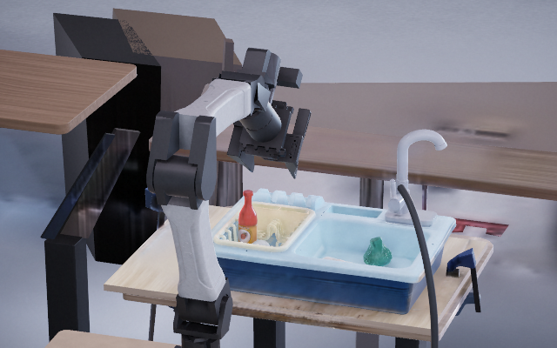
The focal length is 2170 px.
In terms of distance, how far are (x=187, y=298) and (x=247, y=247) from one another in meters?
0.30

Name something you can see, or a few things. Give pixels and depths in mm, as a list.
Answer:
- blue clamp (467,256): 3773 mm
- red bottle (244,234): 3783 mm
- yellow dish rack (271,218): 3850 mm
- green toy broccoli (379,252): 3745 mm

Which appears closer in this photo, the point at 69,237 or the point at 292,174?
the point at 292,174

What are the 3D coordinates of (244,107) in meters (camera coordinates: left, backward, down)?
(0.054, -3.423, -0.105)

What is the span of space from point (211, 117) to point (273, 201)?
0.65 metres

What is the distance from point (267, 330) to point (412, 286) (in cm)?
41.7

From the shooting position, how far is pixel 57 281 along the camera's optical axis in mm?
4614

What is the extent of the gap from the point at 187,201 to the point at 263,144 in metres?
0.34

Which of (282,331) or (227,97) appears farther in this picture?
(282,331)

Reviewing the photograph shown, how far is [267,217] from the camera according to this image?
12.638 ft

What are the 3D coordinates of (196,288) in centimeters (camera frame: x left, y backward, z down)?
(12.9, -339.3, 17.9)

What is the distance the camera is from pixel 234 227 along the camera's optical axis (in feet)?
12.42

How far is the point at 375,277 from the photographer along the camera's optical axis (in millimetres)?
3619

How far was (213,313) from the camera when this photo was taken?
3.41 meters

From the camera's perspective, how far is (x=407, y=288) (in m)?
3.63

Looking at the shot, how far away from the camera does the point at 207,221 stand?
10.985ft

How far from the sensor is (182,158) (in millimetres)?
3270

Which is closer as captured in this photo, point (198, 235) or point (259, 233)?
point (198, 235)
